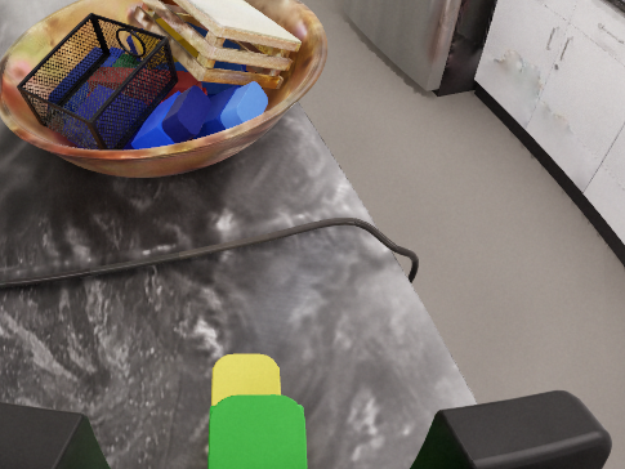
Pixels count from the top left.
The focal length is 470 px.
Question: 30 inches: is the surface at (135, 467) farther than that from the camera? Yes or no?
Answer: No.

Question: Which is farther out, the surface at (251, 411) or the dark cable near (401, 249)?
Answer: The dark cable near (401, 249).

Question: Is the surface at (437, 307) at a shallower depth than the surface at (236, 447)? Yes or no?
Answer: No.

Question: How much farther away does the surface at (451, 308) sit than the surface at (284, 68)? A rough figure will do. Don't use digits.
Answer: Forty inches.

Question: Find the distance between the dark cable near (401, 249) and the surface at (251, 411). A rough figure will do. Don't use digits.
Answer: Eleven inches.

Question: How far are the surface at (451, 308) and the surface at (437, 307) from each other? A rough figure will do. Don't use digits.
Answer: Two inches.

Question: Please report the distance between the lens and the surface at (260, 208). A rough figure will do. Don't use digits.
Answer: Seventeen inches.

